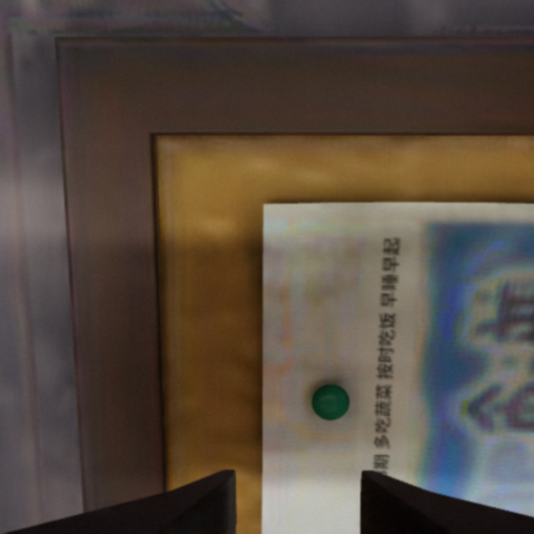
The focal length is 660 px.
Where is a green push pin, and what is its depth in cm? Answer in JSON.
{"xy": [334, 401], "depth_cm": 19.1}
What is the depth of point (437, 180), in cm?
18.5
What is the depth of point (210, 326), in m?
0.193
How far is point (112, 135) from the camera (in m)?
0.178
